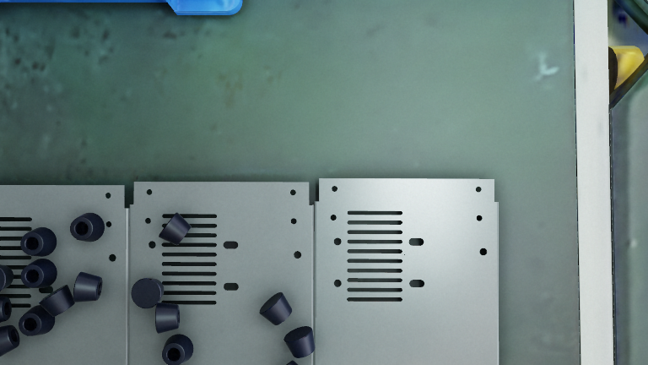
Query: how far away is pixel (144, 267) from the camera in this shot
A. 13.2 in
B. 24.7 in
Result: A.
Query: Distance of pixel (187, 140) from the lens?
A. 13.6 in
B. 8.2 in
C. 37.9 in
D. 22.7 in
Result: A.
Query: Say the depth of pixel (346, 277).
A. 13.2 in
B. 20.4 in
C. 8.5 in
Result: A.
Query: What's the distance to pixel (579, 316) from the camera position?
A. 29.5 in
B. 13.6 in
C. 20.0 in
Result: B.
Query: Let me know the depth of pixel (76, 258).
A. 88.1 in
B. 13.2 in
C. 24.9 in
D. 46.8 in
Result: B.
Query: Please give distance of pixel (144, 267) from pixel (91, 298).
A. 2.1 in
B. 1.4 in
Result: B.
